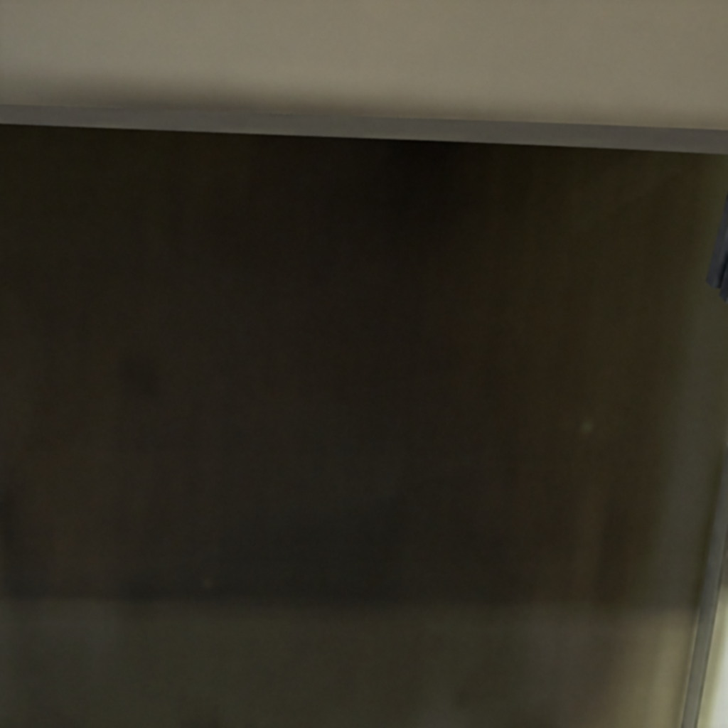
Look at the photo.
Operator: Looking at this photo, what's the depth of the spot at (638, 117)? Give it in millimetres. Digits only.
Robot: 115
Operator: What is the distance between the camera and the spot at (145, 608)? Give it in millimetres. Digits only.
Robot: 269
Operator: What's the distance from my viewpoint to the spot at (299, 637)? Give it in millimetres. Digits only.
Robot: 273
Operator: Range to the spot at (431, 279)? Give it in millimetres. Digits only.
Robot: 248
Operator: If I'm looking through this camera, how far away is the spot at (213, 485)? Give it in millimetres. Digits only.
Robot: 260
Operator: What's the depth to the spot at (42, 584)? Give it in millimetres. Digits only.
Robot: 266
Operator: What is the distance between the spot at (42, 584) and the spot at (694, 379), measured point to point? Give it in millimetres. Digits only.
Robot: 208
